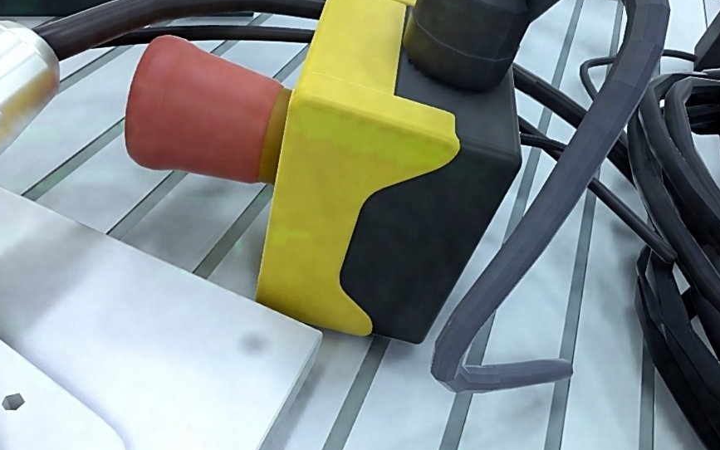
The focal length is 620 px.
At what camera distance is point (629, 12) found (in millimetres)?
108

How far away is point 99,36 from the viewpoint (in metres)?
0.161

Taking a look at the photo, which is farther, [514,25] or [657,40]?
[514,25]

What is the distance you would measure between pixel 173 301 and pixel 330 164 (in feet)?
0.201

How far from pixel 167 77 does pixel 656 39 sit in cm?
11.8

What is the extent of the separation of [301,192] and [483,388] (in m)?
0.068

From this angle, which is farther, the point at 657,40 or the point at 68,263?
the point at 68,263

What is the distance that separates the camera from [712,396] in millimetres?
176

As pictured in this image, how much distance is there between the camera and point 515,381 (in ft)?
0.541

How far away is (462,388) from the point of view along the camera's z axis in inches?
5.81

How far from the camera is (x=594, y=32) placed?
410 millimetres

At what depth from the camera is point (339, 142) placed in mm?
140

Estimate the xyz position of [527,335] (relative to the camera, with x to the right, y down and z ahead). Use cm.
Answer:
(5.8, 3.8, 21.0)

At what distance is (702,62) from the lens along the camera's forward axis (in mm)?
384

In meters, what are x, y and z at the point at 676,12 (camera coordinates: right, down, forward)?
(0.249, -0.167, 0.481)

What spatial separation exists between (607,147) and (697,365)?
0.108m

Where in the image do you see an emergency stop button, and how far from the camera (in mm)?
(370, 196), 150 mm

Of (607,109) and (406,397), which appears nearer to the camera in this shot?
(607,109)
